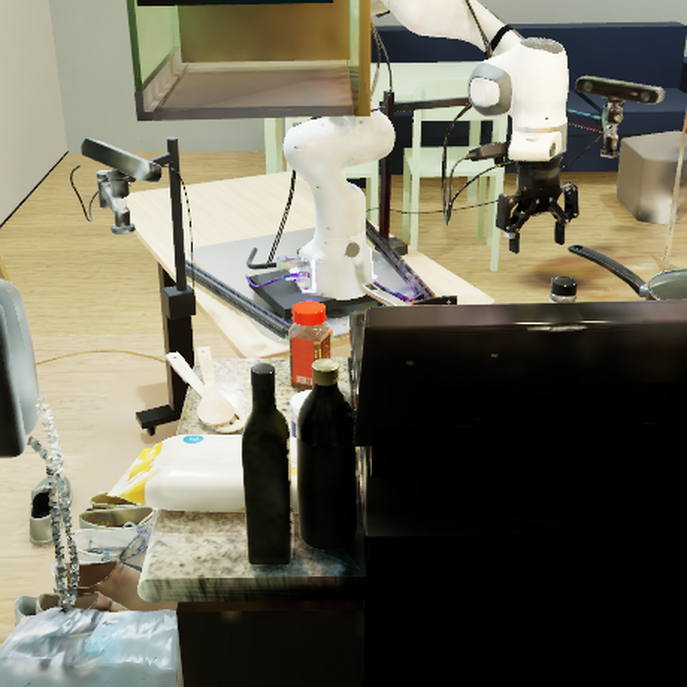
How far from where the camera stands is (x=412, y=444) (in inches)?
44.30

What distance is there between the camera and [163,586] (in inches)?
47.44

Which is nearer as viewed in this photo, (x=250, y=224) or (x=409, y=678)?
(x=409, y=678)

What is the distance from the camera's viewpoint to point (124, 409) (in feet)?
10.609

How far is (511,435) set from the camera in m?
1.123

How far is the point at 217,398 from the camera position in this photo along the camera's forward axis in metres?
1.573

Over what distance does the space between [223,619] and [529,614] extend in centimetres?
40.4

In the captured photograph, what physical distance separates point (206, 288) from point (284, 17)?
1113 mm

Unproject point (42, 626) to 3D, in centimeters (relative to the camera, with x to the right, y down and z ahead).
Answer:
(-46.7, 43.8, 147.5)

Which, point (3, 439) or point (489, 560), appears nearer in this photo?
point (3, 439)

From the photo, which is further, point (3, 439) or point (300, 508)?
point (300, 508)

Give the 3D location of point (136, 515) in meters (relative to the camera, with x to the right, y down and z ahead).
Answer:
(-0.419, 0.349, 1.922)

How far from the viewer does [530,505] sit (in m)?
1.178

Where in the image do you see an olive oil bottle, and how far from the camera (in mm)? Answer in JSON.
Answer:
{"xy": [323, 411], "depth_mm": 1165}

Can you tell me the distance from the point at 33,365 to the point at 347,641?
527 mm

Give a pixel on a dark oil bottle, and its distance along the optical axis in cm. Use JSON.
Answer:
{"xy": [263, 498], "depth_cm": 117.0}

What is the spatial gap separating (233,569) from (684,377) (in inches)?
23.62

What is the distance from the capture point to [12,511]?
107.35 inches

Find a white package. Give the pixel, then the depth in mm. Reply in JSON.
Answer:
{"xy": [188, 472], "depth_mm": 1307}

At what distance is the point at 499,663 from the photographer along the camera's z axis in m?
1.314
